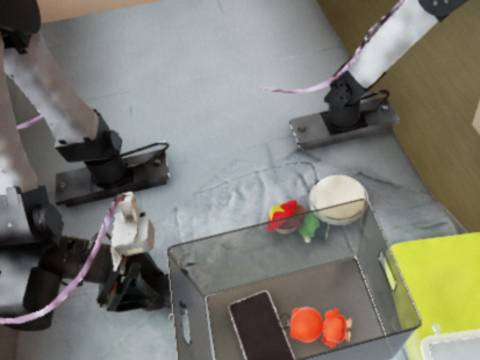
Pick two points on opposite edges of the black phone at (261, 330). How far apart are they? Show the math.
Real size ≈ 6.8 cm
Opposite edges: (238, 338), (282, 324)
Size in the image = √((282 - 238)² + (338 - 324)²) = 46 px
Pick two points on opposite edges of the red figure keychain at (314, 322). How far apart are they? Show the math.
Real size ≈ 4.2 cm
Opposite edges: (314, 340), (315, 310)
Size in the image = √((315 - 314)² + (340 - 310)²) = 30 px
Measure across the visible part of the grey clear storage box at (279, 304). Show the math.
Real size ≈ 30.4 cm
Opposite edges: (174, 331), (401, 274)
Size in the image = √((401 - 174)² + (331 - 274)²) = 234 px
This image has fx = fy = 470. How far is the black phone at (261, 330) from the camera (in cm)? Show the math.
Depth = focal length × real size / size in the image = 470 × 6.8 / 46 = 69.5 cm
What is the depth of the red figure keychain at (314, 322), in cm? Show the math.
Depth = focal length × real size / size in the image = 470 × 4.2 / 30 = 65.8 cm
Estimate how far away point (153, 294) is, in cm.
68.2
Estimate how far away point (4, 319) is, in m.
0.519
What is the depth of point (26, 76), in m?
0.618
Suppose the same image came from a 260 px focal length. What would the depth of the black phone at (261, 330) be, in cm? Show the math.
Depth = focal length × real size / size in the image = 260 × 6.8 / 46 = 38.4 cm
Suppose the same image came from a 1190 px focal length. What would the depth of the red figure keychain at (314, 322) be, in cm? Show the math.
Depth = focal length × real size / size in the image = 1190 × 4.2 / 30 = 166.6 cm
